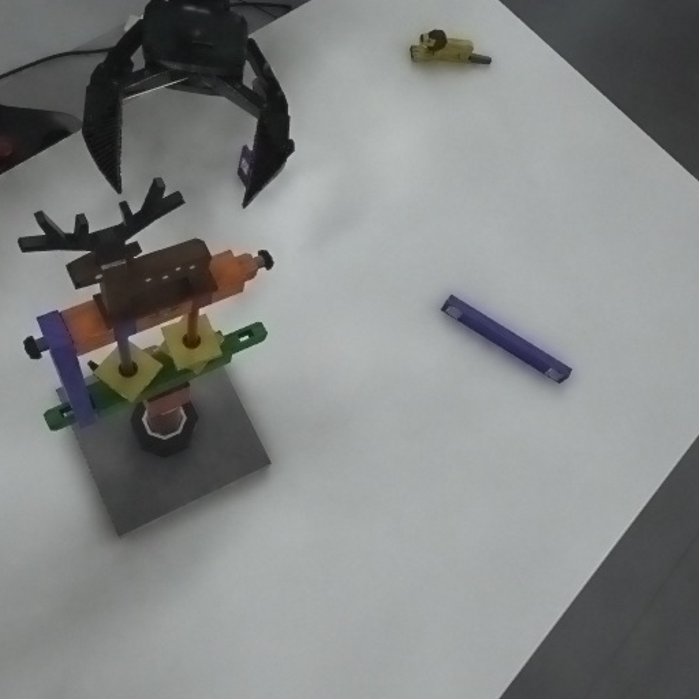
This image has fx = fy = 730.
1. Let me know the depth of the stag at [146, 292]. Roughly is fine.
35 cm
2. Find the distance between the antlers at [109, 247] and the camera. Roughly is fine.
29 cm
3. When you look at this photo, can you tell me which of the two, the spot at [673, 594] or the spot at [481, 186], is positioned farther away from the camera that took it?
the spot at [673, 594]
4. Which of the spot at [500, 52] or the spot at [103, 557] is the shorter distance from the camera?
the spot at [103, 557]
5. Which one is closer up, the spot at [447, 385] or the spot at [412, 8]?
the spot at [447, 385]
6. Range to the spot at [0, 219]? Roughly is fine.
62 cm
